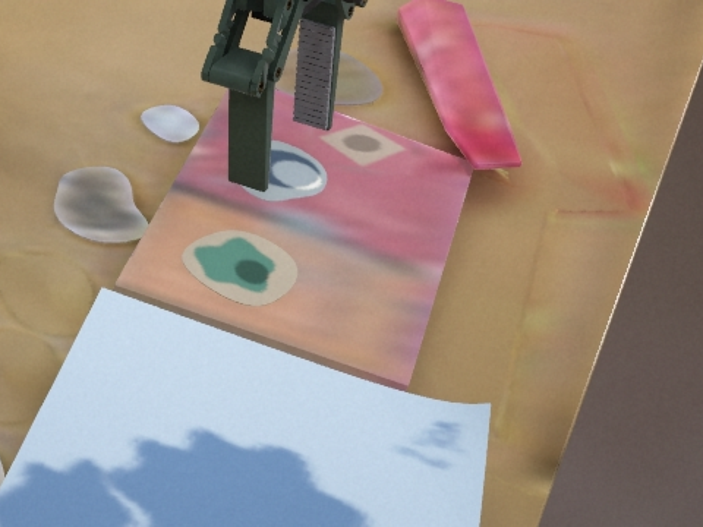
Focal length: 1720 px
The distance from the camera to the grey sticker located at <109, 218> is 96.7 cm.
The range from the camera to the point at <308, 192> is 100.5 cm.
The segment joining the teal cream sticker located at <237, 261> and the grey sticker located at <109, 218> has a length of 8.3 cm.
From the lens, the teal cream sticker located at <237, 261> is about 93.8 cm away.
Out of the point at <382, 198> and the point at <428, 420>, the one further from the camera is the point at <382, 198>.
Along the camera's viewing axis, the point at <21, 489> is 75.0 cm out.
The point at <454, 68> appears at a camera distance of 115.1 cm.
